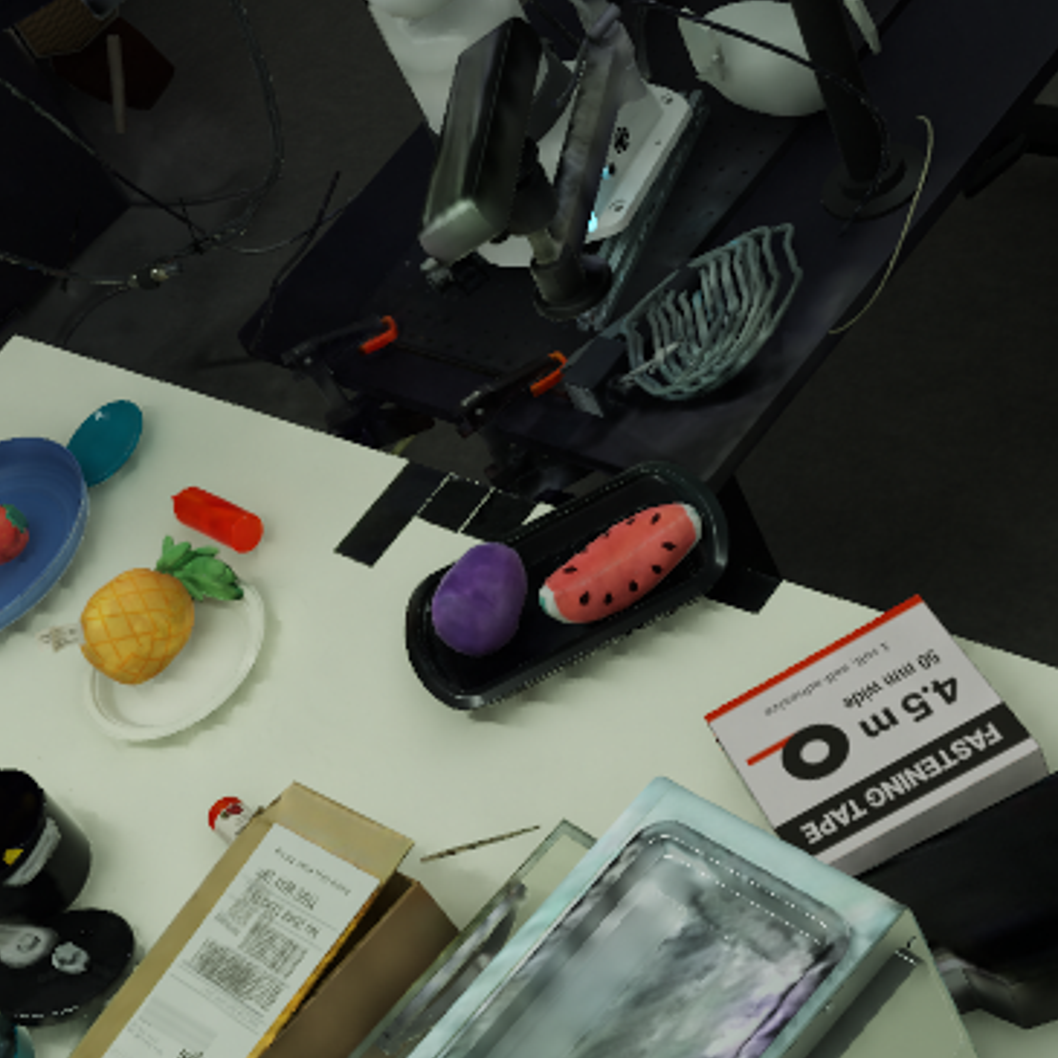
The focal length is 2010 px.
> Is the breadth of the purple rounded toy at [473, 586] smaller than 0.1 meters? Reply YES or NO.
YES
> Range to the small teal plate at [114, 430]? Answer in meters. Answer in a sentence.
The depth of the small teal plate at [114, 430] is 1.94 meters.
